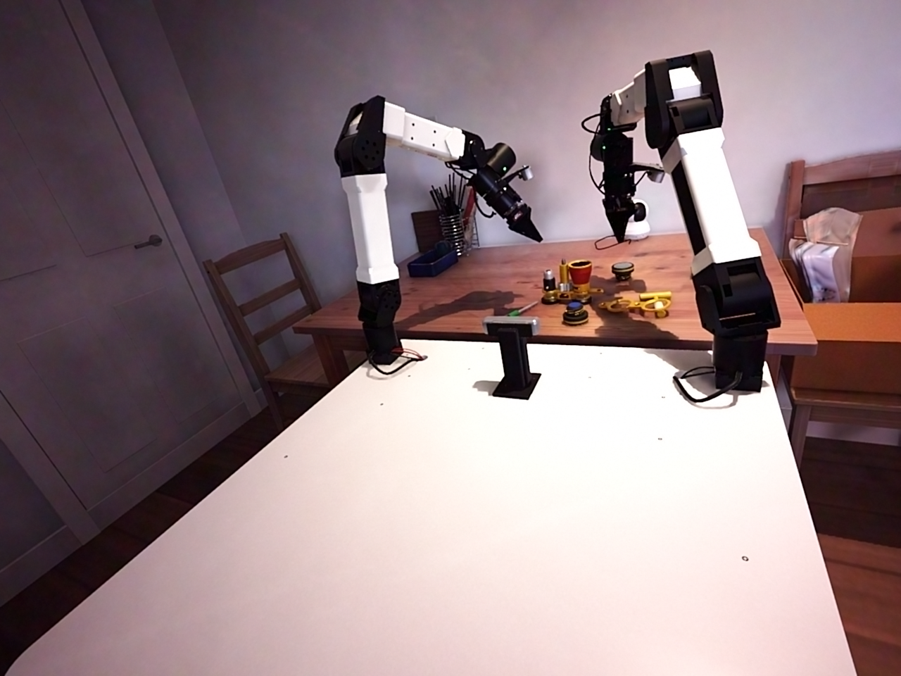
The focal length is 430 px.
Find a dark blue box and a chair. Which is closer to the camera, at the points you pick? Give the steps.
Dark blue box: at (421, 265), depth: about 142.1 cm
Chair: at (309, 365), depth: about 172.0 cm
Comparison: 142.1 < 172.0
Closer to the camera: dark blue box
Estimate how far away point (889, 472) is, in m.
1.298
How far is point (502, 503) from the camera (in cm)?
48.9
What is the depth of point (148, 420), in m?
1.877
